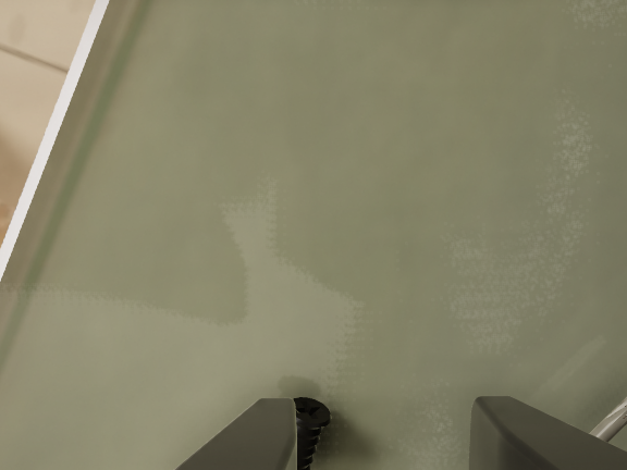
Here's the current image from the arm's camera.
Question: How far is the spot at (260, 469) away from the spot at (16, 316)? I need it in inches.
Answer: 2 in

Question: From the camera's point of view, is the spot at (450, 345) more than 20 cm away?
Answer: no

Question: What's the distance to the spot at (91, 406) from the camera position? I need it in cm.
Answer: 12 cm

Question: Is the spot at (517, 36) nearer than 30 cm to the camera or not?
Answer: yes

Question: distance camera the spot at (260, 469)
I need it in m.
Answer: 0.08 m

